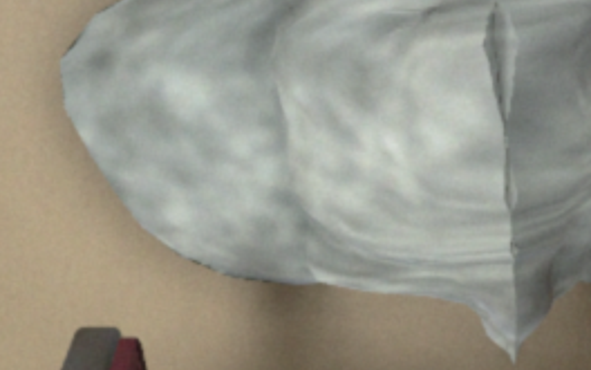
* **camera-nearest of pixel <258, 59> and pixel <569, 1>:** pixel <569, 1>
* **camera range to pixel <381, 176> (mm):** 153
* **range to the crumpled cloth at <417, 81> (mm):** 141
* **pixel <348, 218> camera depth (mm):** 158
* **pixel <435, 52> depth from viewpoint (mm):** 137
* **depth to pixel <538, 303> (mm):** 148
